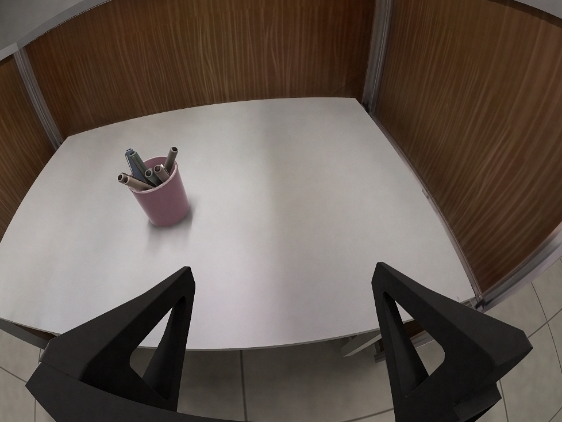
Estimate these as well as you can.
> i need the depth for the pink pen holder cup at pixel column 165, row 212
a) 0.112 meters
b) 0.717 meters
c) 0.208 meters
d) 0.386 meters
d) 0.386 meters
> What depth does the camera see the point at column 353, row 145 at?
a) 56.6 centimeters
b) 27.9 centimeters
a) 56.6 centimeters
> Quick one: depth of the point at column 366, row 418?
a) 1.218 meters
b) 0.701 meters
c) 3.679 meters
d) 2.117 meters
b) 0.701 meters
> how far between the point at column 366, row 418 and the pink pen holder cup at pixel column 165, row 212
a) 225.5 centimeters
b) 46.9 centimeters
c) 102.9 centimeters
c) 102.9 centimeters
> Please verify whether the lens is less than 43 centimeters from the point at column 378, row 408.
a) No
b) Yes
a) No
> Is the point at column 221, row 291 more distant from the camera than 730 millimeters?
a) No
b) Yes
a) No
